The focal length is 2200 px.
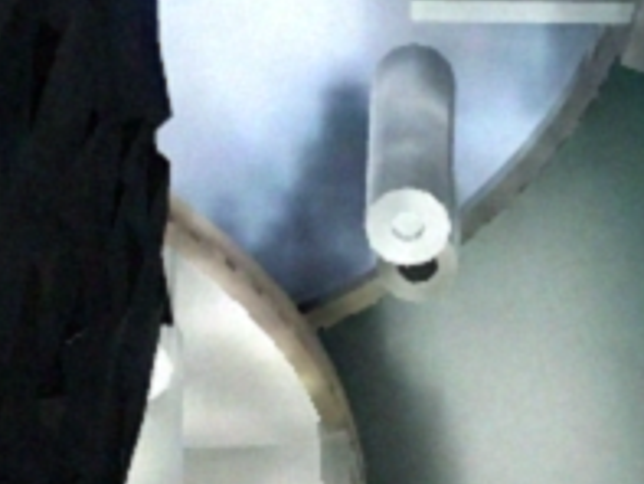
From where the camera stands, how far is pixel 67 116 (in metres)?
0.07

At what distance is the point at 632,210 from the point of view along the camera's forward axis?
162 mm

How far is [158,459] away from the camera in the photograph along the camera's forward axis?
0.14m

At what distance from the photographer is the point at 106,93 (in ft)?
0.25

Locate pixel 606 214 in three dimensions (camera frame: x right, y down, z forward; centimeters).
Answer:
(2.1, -0.2, 16.2)

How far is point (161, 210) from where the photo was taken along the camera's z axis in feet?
0.30

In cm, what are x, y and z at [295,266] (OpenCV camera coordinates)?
(-0.2, 0.2, 16.2)

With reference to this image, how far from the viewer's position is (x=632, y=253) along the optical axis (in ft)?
0.54

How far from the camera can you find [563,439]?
0.558ft

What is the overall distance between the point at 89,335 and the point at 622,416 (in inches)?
3.92

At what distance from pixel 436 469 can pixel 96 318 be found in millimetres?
100

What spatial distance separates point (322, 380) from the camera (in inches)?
6.10

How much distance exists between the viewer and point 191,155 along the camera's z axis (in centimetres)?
15.8

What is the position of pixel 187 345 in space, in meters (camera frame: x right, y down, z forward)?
(-0.009, 0.007, 0.154)
